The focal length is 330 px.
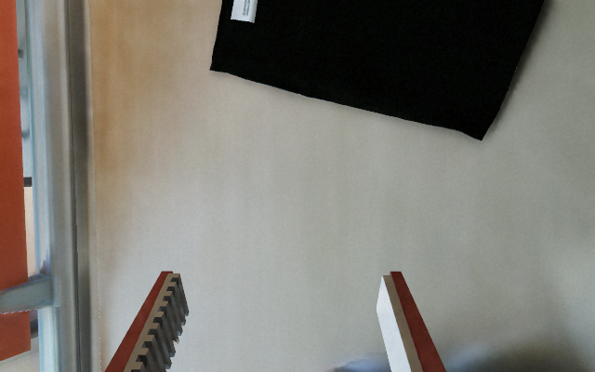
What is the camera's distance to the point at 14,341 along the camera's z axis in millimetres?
558

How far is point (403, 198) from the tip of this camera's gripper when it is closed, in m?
0.198

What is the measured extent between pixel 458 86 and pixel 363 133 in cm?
8.6

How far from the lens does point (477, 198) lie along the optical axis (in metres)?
0.259

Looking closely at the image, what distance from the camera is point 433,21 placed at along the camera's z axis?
26.7 cm

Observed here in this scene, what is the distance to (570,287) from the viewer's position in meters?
0.230

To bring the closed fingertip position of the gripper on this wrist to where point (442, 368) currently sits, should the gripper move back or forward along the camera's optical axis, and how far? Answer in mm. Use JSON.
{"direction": "back", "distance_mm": 34}

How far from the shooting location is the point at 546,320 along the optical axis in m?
0.239

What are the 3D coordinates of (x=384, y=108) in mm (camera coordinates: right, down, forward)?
(76, -68, 291)

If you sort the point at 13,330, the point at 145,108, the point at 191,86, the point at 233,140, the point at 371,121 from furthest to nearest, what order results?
the point at 13,330 → the point at 145,108 → the point at 191,86 → the point at 233,140 → the point at 371,121

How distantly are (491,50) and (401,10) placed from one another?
8.1 centimetres

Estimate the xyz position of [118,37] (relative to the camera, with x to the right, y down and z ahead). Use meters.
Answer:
(-0.281, -0.233, 0.525)

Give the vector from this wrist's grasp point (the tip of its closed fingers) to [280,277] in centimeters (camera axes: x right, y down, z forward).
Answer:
(-1.3, 6.3, 24.9)

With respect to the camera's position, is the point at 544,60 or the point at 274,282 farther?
the point at 274,282

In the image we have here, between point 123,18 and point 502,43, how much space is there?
0.523 m

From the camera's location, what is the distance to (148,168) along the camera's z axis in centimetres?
49.8

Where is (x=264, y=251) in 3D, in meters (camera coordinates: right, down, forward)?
(-0.038, 0.075, 0.381)

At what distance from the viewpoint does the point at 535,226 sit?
23.9 centimetres

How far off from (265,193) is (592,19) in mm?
301

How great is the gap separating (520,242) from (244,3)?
352 millimetres

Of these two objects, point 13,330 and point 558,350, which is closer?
point 558,350

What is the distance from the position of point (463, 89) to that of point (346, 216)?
146mm

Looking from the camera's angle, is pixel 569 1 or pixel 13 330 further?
pixel 13 330

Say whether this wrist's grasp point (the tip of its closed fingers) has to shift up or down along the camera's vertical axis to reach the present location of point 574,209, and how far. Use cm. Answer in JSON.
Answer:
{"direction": "up", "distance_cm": 2.2}

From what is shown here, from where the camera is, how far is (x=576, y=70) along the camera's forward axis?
22.3 cm

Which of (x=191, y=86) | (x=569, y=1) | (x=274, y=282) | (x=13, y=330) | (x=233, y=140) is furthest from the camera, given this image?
(x=13, y=330)

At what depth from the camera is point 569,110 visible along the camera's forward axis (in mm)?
226
